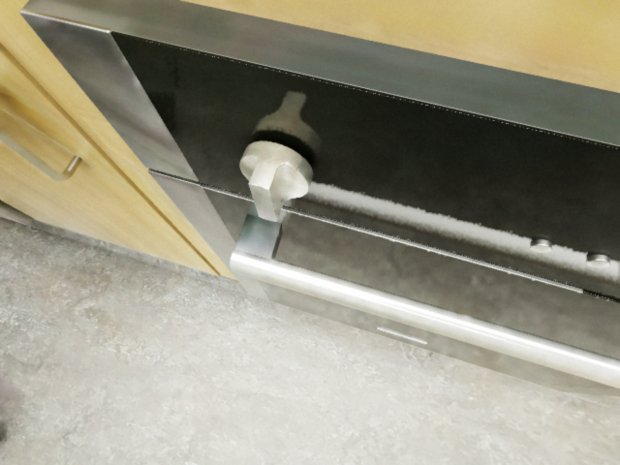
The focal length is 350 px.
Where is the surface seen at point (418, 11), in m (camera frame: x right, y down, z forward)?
(0.039, -0.079, 0.124)

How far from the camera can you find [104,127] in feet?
0.92

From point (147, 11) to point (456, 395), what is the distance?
85.1 cm

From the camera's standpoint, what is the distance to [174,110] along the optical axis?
0.593ft

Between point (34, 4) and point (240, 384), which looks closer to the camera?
point (34, 4)

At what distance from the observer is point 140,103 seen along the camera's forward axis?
0.601 ft

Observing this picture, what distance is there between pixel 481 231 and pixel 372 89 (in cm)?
11.3

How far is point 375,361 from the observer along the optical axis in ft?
2.57

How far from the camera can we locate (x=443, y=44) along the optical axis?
5.21 inches

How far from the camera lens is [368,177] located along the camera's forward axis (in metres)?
0.18

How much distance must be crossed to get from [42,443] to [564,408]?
111.0 cm

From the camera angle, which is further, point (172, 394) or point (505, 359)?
point (172, 394)

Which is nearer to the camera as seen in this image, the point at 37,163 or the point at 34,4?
the point at 34,4

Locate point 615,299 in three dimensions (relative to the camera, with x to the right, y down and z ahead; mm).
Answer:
(200, 44, 226)

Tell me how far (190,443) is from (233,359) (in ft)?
0.59

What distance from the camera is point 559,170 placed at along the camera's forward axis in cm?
13.7

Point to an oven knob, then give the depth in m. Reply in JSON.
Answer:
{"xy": [275, 165], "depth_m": 0.167}

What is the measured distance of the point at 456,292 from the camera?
0.30 meters
